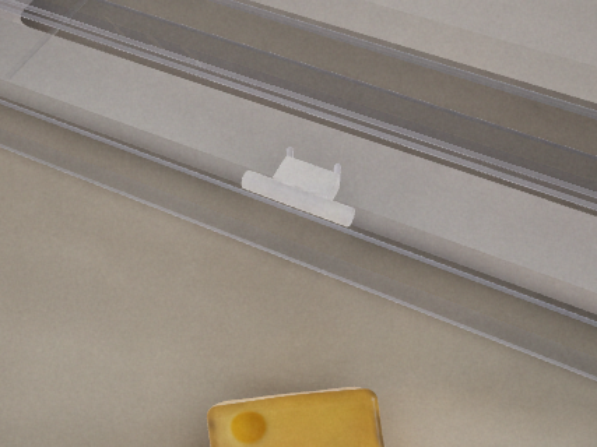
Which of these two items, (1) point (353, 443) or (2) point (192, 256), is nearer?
(1) point (353, 443)

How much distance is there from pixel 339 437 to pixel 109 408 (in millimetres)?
75

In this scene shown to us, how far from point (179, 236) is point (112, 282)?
23 millimetres

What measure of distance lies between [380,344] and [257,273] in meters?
0.041

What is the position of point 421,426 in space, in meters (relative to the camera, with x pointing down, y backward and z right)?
(0.051, -0.181, 0.031)

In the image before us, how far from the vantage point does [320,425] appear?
13.7cm

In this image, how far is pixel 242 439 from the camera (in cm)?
13.7

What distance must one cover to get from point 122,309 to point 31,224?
43 millimetres

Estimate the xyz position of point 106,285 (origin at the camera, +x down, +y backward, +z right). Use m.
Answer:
(0.018, -0.206, -0.054)

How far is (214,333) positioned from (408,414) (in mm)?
56

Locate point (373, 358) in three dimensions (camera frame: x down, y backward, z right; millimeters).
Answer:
(36, -191, 20)

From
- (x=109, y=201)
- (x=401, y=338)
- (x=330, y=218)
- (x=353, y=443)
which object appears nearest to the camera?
(x=353, y=443)

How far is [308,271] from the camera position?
0.677 ft

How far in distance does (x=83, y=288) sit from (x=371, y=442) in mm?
104

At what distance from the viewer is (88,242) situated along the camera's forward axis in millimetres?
214

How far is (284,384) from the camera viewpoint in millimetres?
188

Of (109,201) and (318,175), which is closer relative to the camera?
(318,175)

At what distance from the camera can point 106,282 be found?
0.206 m

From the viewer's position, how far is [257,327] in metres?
0.197

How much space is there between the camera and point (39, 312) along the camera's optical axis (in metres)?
0.202

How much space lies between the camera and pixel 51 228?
21.7 cm

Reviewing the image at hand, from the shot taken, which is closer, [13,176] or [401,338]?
[401,338]

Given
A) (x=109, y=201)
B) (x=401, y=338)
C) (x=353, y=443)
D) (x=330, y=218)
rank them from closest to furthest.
(x=353, y=443) < (x=330, y=218) < (x=401, y=338) < (x=109, y=201)
